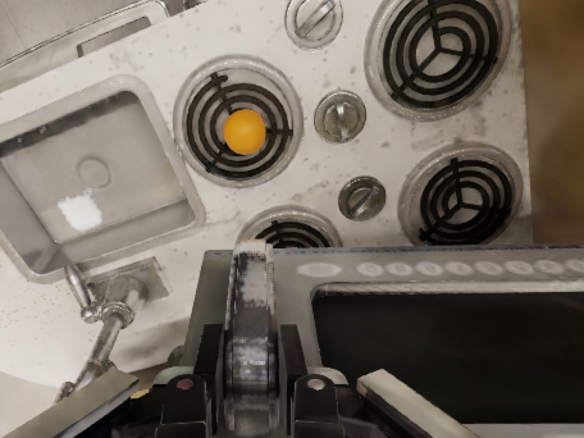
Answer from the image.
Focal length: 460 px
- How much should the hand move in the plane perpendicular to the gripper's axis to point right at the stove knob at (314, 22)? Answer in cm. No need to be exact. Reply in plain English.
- To line the gripper up with the stove knob at (314, 22), it should move 6 centimeters right and 15 centimeters up.
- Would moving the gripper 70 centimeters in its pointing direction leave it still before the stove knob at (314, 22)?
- no
